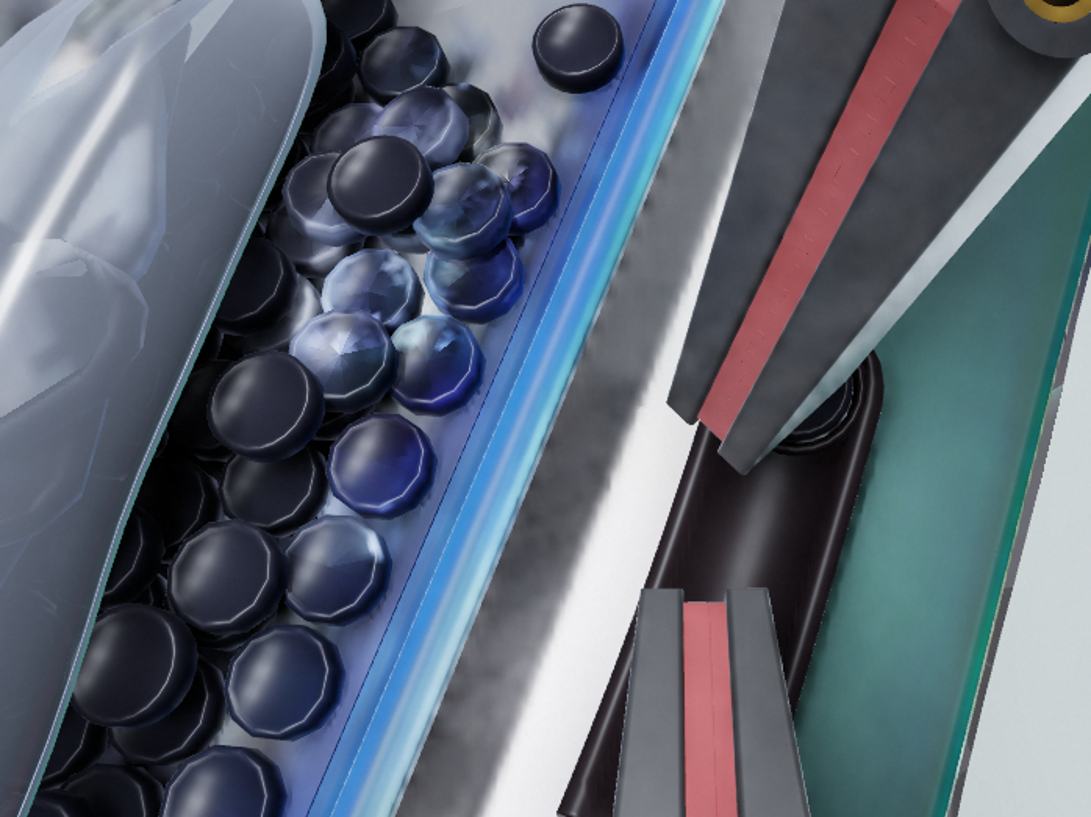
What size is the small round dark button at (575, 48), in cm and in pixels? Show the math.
Real span ≈ 1.6 cm
Opposite edges: (534, 59), (623, 37)
Span in pixels = √((623 − 534)² + (59 − 37)²) = 92 px
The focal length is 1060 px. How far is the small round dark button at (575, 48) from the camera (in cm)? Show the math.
Depth = focal length × real span / span in pixels = 1060 × 1.6 / 92 = 18.4 cm
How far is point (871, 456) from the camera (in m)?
0.166
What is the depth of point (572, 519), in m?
0.165
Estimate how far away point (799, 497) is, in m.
0.157
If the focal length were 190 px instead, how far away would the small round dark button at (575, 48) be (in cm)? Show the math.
Depth = focal length × real span / span in pixels = 190 × 1.6 / 92 = 3.3 cm
